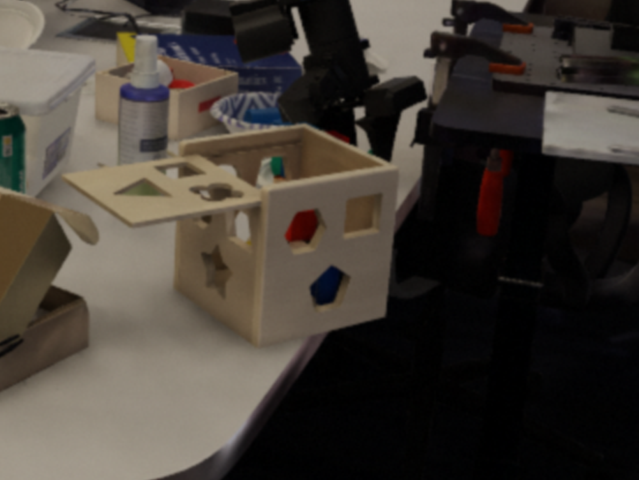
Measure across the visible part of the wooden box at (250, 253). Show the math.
Actual span ≈ 19.6 cm
Edge pixels: (221, 136), (273, 344)
Span in pixels = sqrt((273 - 221)^2 + (344 - 136)^2) = 214 px
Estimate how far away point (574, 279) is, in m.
2.022
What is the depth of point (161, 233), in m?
1.344
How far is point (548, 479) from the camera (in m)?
2.379
